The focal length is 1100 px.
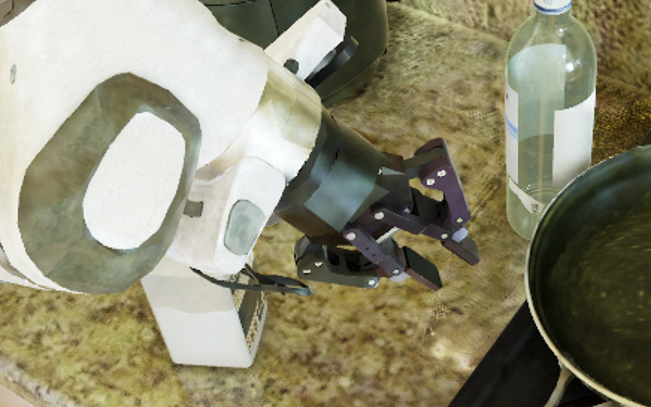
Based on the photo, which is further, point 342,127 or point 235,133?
point 342,127

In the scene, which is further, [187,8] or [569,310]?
[569,310]

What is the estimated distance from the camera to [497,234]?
101.8 centimetres

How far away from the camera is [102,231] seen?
21.51 inches

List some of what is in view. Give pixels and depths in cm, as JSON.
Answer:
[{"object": "clear bottle", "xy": [533, 60], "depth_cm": 85.8}]

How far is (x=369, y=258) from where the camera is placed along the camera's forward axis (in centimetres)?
73.2

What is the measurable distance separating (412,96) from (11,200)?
0.679 metres

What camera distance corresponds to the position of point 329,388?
92.5 centimetres

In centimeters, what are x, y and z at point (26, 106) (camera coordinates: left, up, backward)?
(14.5, 4.7, -54.9)

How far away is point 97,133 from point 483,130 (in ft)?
2.088

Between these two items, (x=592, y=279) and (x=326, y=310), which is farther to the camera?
(x=326, y=310)

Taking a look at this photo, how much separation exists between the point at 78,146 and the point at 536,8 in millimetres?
433

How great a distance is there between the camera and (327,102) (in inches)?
45.54

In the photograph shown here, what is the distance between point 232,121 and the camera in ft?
1.989

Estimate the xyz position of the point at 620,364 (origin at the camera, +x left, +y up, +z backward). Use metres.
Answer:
(-0.227, -0.125, -0.831)

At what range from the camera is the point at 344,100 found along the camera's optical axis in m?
1.176

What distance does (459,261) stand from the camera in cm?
100.1

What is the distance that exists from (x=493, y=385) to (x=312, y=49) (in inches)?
12.24
